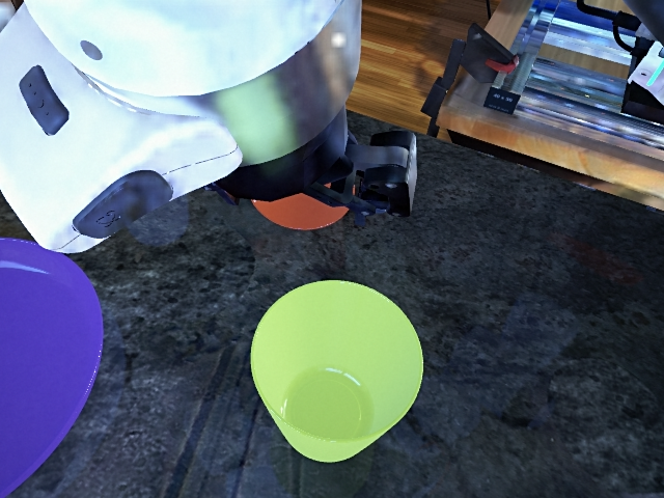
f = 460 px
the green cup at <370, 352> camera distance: 0.255 meters
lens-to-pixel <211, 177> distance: 0.145 meters
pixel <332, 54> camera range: 0.123 meters
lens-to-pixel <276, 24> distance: 0.098 meters
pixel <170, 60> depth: 0.097 meters
